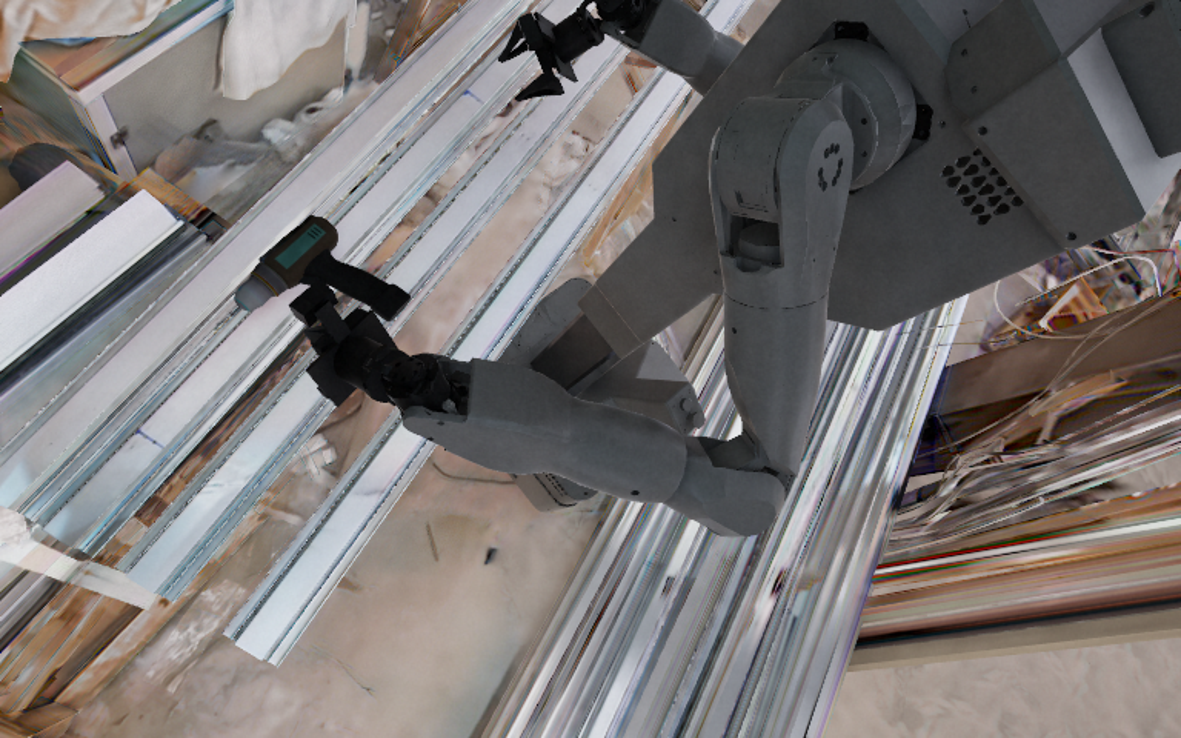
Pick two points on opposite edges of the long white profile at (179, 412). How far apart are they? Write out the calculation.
Physical span ≈ 8.8 cm
Edge pixels: (158, 392), (204, 436)
Apparent span = sqrt((204 - 158)^2 + (436 - 392)^2) = 64 px
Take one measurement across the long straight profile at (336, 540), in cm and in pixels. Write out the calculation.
Physical span ≈ 8.6 cm
Edge pixels: (307, 519), (356, 556)
Apparent span = sqrt((356 - 307)^2 + (556 - 519)^2) = 61 px
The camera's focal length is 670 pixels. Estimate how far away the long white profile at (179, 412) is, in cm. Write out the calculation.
Depth = focal length * physical span / apparent span = 670 * 8.8 / 64 = 92.1 cm
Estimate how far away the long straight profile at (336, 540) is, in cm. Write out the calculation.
Depth = focal length * physical span / apparent span = 670 * 8.6 / 61 = 94.5 cm
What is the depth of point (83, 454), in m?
0.86
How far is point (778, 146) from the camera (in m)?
0.62
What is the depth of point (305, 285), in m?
1.01
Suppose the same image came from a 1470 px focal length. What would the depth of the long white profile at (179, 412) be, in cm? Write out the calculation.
Depth = focal length * physical span / apparent span = 1470 * 8.8 / 64 = 202.1 cm
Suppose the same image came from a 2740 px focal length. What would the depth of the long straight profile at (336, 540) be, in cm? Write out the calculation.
Depth = focal length * physical span / apparent span = 2740 * 8.6 / 61 = 386.3 cm
